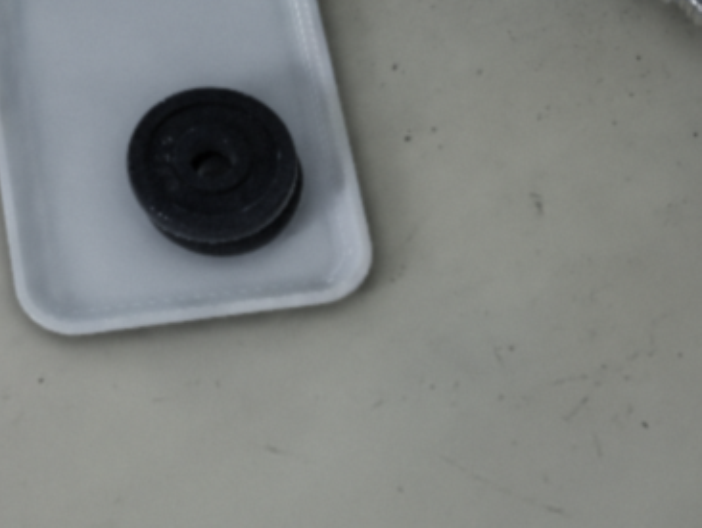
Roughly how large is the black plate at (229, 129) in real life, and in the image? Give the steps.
True span ≈ 9.5 cm
Edge pixels: (126, 164), (297, 164)
Span in the image = 297 − 126 = 171 px
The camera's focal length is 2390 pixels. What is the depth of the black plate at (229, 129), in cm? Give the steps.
Depth = focal length × true span / span in the image = 2390 × 9.5 / 171 = 132.8 cm
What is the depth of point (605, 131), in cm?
138.3
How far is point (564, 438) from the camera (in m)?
1.28
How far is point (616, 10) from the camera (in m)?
1.43
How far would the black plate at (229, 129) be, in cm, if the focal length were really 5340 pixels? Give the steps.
Depth = focal length × true span / span in the image = 5340 × 9.5 / 171 = 296.7 cm
